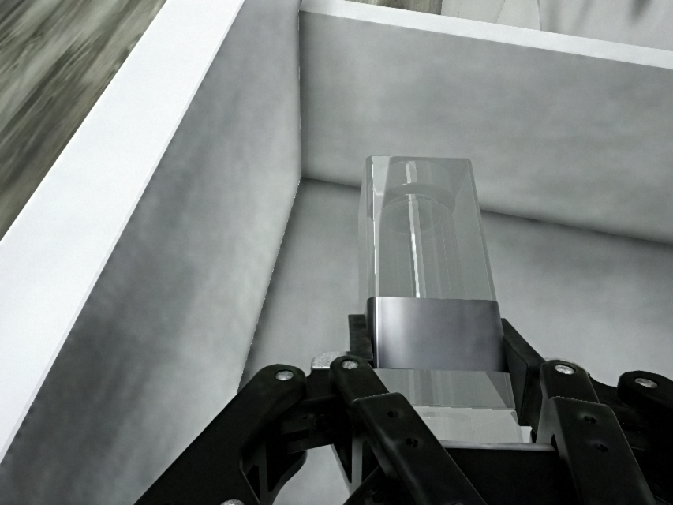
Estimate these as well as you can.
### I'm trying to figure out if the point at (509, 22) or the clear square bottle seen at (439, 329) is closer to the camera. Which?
Checking the point at (509, 22) against the clear square bottle seen at (439, 329), the one with less depth is the clear square bottle seen at (439, 329).

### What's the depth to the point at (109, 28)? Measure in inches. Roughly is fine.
The point at (109, 28) has a depth from the camera of 55 in.

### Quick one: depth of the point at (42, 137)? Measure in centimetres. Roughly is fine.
Measured from the camera, the point at (42, 137) is 114 cm away.

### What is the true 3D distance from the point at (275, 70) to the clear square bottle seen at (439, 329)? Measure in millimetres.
The actual distance between the point at (275, 70) and the clear square bottle seen at (439, 329) is close to 107 mm.

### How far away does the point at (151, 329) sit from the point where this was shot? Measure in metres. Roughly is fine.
From the viewpoint of this photo, the point at (151, 329) is 0.09 m away.

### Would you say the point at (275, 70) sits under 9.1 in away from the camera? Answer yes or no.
yes

